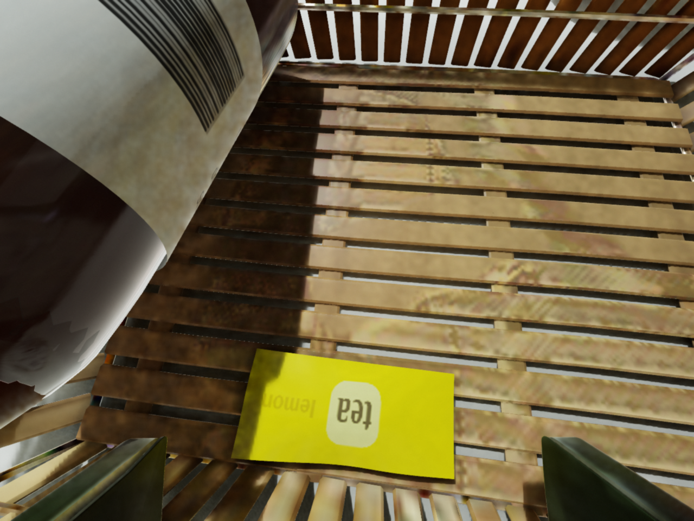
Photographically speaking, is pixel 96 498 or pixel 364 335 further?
pixel 364 335

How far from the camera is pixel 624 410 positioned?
2.93 inches

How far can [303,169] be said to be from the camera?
102 mm

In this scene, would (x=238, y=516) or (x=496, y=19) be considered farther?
(x=496, y=19)

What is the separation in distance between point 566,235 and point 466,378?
0.066m

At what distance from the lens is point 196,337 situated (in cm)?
8.5

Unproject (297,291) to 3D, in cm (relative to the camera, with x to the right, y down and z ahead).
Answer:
(-1.8, 1.1, 8.8)

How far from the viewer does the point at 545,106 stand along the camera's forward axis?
0.107 metres

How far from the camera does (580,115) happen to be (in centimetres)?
10.6

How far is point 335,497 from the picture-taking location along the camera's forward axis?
6.9 centimetres

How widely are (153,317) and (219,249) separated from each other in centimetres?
3.2

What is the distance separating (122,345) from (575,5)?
8.52 inches

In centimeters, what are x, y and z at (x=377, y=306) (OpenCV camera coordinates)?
(1.1, 1.6, 8.6)

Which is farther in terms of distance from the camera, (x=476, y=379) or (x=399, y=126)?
(x=399, y=126)

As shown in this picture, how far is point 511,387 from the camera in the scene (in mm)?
78

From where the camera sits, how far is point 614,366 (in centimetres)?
7.8

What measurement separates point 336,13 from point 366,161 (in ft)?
0.228

